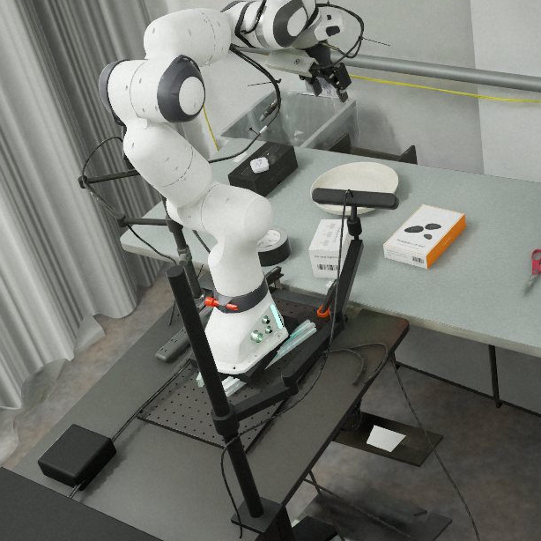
range offset pixel <231, 79> behind the red handled scissors at <540, 269>: 1.31 m
closer to camera (pixel <459, 210> vs pixel <196, 37>): pixel <196, 37>
pixel <247, 364> observed depth: 2.03 m
pixel <216, 310> camera depth: 2.06 m
depth of pixel <510, 91>: 2.71 m
distance camera to pixel <275, 187>: 2.74 m
